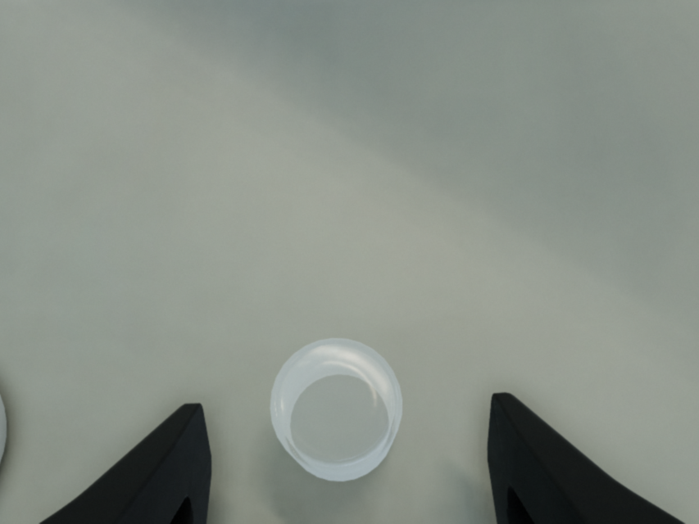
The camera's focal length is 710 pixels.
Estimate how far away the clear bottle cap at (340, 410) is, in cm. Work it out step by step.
True span ≈ 2.2 cm
Edge pixels: (288, 358), (385, 455)
Span in the image = √((385 − 288)² + (455 − 358)²) = 137 px
Distance = focal length × true span / span in the image = 710 × 2.2 / 137 = 11.4 cm
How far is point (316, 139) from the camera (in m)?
0.16
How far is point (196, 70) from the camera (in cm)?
16.7
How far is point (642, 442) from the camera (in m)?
0.14
